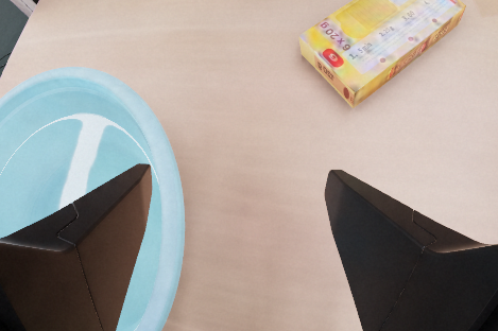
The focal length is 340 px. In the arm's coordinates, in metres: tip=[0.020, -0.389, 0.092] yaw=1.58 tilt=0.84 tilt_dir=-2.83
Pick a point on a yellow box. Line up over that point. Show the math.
Yellow box: pixel (363, 35)
Spot straight below the gripper: (288, 229)
Offset right in the image ≈ 0.073 m
Offset up in the image ≈ 0.149 m
Image right, in the arm's axes = (cos(yaw), sin(yaw)) = (cos(1.58), sin(1.58)) = (-0.009, 1.000)
Image up, in the arm's axes = (-sin(yaw), cos(yaw)) = (-1.000, -0.009)
Move = offset right * image right + offset up * image up = 0.073 * (-0.009, 1.000) + 0.149 * (-1.000, -0.009) = (-0.150, 0.072) m
New position = tip + move = (0.020, -0.389) + (-0.150, 0.072) = (-0.130, -0.317) m
Distance to move = sqrt((-0.150)^2 + 0.072^2) = 0.166 m
Lined up already (within 0.02 m)? 0.166 >= 0.02, so no
